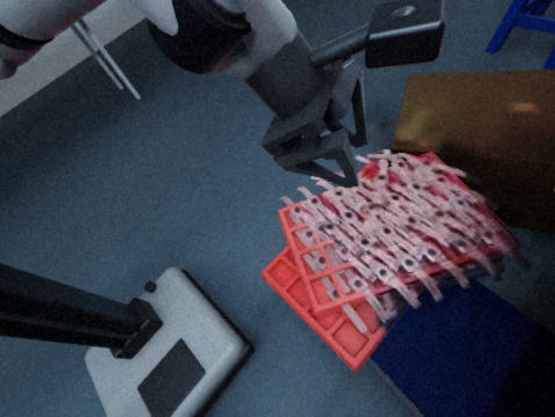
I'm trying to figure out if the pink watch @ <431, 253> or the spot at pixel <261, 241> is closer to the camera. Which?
the pink watch @ <431, 253>
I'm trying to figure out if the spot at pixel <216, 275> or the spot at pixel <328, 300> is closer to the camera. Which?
the spot at pixel <328, 300>
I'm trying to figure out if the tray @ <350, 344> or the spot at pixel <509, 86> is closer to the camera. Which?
the tray @ <350, 344>
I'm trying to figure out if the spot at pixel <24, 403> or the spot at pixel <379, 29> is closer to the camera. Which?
the spot at pixel <379, 29>
